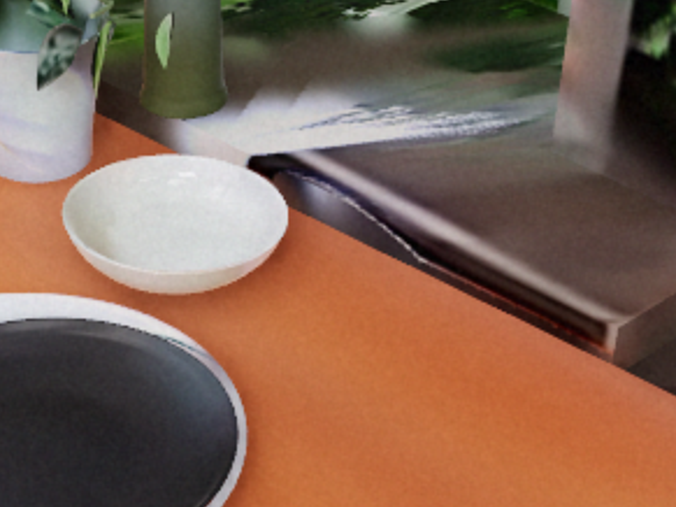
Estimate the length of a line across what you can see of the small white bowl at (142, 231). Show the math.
Actual size ≈ 14.4 cm
Edge pixels: (65, 224), (288, 224)
Size in pixels = 288 - 65 = 223 px
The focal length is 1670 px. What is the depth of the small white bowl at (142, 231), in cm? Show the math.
Distance from the camera = focal length × actual size / size in pixels = 1670 × 14.4 / 223 = 107.8 cm
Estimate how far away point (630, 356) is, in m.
1.044
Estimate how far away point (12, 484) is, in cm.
90.7
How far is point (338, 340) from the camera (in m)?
1.026
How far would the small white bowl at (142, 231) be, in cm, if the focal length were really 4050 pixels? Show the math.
Distance from the camera = focal length × actual size / size in pixels = 4050 × 14.4 / 223 = 261.5 cm
